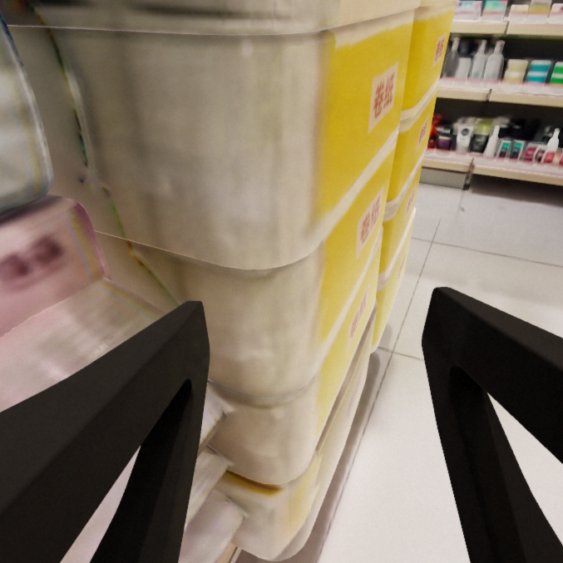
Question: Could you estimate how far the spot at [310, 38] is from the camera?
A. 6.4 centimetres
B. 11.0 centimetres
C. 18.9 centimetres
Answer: C

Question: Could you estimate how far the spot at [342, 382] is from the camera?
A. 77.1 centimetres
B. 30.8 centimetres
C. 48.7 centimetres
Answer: C

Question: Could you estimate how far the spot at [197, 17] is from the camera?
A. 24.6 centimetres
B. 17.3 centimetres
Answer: B

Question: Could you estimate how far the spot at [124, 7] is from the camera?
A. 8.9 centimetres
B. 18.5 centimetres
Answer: B

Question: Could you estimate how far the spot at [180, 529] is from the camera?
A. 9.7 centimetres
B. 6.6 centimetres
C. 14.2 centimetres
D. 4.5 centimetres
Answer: B

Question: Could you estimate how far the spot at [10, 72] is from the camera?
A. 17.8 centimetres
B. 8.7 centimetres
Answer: A

